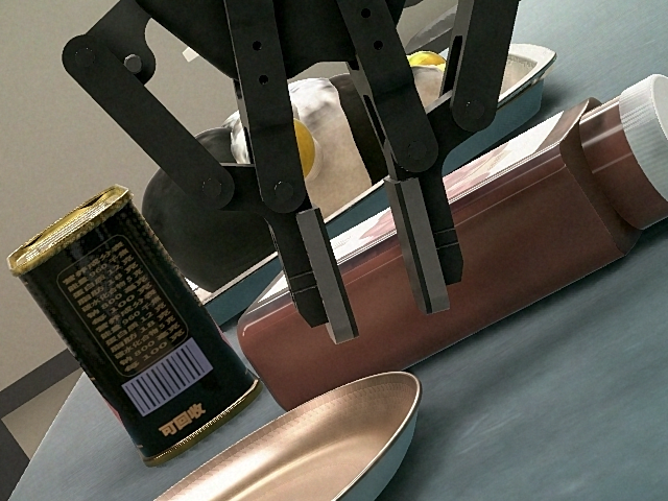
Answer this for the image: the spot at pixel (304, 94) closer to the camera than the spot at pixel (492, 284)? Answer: No.
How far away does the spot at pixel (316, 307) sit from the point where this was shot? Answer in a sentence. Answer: It's 21.0 in away.
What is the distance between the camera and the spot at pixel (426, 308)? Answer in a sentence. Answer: It's about 21.0 in away.
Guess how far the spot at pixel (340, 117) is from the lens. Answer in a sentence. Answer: That's 37.1 in.
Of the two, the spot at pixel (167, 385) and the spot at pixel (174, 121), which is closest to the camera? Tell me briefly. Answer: Closer: the spot at pixel (174, 121)
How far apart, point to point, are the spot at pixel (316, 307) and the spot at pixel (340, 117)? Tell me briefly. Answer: Just about 16.5 in.
